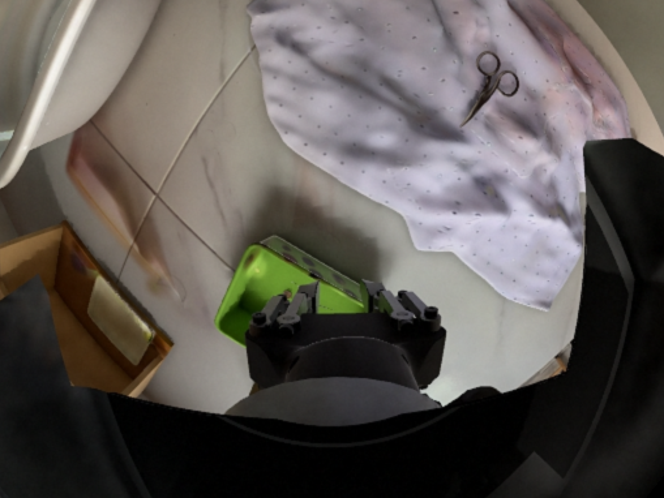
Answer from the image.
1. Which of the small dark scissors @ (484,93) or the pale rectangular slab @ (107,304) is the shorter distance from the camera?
the small dark scissors
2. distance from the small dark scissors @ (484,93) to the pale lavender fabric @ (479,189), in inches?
3.5in
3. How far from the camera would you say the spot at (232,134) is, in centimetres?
28.3cm
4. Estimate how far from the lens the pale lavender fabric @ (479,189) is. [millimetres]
237mm
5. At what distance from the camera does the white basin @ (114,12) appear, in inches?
6.4in
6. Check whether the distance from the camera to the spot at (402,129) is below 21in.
yes
